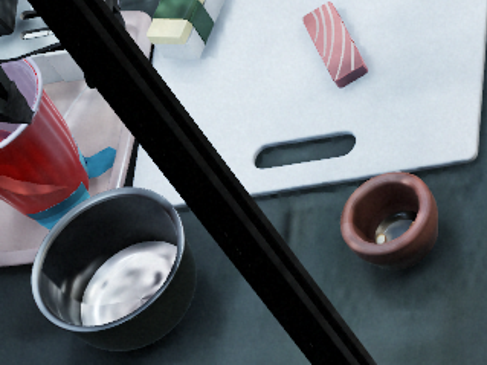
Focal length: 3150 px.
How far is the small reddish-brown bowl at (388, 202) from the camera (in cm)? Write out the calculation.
Real span ≈ 6.9 cm
Opposite edges: (357, 256), (427, 186)
Apparent span = √((427 − 357)² + (256 − 186)²) = 99 px
Depth = focal length × real span ÷ apparent span = 3150 × 6.9 ÷ 99 = 219.5 cm
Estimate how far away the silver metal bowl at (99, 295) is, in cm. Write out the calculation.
Real span ≈ 11.8 cm
Opposite edges: (33, 300), (190, 245)
Apparent span = √((190 − 33)² + (300 − 245)²) = 166 px
Depth = focal length × real span ÷ apparent span = 3150 × 11.8 ÷ 166 = 223.9 cm
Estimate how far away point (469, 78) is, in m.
2.284
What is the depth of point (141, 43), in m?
2.411
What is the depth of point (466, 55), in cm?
229.8
